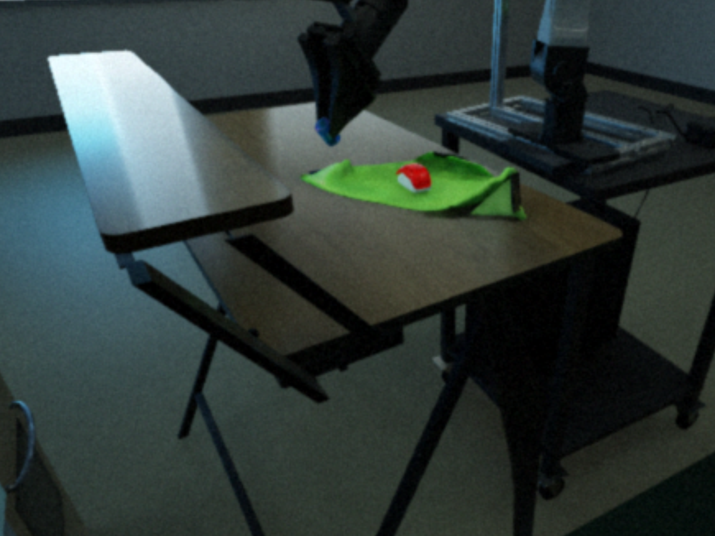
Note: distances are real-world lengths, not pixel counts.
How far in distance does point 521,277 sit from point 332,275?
0.192m

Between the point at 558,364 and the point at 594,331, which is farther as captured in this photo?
the point at 594,331

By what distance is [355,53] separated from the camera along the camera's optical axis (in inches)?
29.01

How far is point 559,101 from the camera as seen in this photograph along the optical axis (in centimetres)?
81.1

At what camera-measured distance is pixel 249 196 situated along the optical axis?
41.9 cm

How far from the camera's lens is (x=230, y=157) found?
1.646ft

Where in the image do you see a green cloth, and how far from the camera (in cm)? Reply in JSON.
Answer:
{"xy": [382, 183], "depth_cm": 77.7}

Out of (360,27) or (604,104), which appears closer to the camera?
(360,27)

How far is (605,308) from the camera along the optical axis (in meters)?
1.256

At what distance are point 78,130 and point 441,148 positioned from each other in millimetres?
515

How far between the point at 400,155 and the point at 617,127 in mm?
385

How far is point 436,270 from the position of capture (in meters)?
0.559

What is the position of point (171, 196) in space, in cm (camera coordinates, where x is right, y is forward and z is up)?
(-13.2, 42.7, 5.0)

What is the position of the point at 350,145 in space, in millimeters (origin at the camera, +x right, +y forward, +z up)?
(-8, 942, 201)

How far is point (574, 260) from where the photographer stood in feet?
1.882

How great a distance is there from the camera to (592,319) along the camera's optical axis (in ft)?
4.117

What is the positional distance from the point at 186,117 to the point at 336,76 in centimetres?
19.9

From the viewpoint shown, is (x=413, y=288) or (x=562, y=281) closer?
(x=413, y=288)
